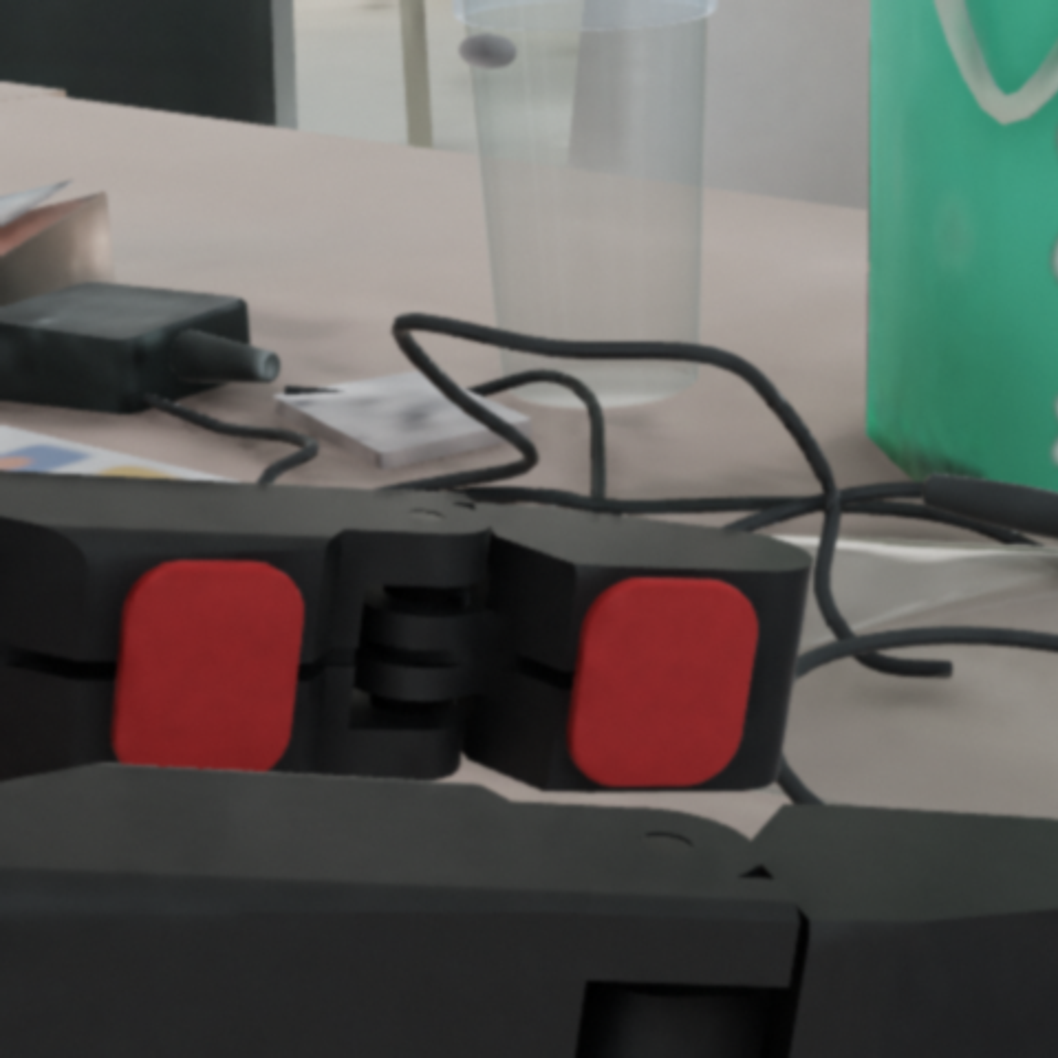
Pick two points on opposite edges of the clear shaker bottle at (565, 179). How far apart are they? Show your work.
Real span: about 7.5 cm
Endpoints: (480, 179), (703, 179)
Apparent span = 703 - 480 = 223 px
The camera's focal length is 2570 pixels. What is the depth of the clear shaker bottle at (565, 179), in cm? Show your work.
Distance from the camera = focal length * real span / apparent span = 2570 * 7.5 / 223 = 86.4 cm
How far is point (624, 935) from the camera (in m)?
0.266
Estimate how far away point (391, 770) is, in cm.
40.5
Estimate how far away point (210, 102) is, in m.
2.165
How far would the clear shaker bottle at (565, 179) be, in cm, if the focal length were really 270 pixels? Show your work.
Distance from the camera = focal length * real span / apparent span = 270 * 7.5 / 223 = 9.1 cm
